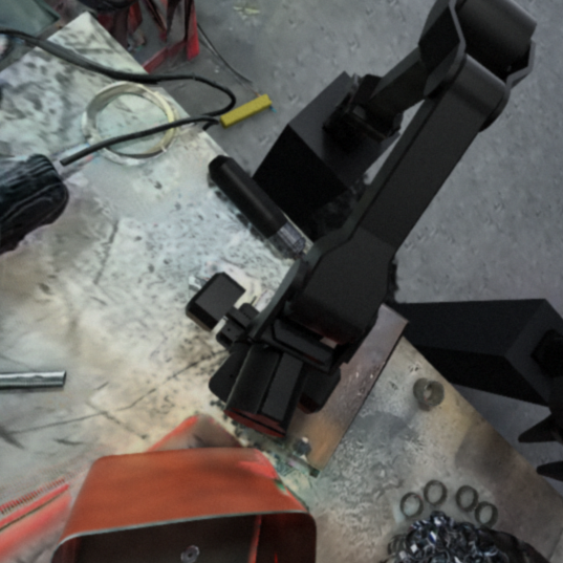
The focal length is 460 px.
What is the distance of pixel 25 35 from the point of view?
59.6 centimetres

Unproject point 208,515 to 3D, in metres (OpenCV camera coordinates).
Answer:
(-0.067, 0.216, 0.434)

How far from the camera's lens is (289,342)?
37.4 centimetres

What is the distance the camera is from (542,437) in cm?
56.5

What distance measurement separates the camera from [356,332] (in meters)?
0.35

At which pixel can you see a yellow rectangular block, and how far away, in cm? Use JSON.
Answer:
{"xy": [239, 113], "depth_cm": 129.3}

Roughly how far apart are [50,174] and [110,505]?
0.39 metres

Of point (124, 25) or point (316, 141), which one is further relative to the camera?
point (124, 25)

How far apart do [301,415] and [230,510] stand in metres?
0.23

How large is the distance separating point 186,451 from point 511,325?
0.61 metres

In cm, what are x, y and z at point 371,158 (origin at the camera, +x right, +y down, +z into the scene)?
(14.9, -20.2, 74.4)

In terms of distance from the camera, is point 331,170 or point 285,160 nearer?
point 331,170

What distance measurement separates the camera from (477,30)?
338 mm

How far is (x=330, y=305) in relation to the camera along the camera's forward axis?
1.132ft

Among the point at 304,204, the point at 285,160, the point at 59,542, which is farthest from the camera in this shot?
the point at 304,204

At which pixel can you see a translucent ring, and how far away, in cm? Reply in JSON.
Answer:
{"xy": [93, 111], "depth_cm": 63.6}

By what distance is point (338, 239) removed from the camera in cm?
34.9

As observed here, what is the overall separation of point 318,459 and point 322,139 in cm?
48.6

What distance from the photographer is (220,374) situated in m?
0.46
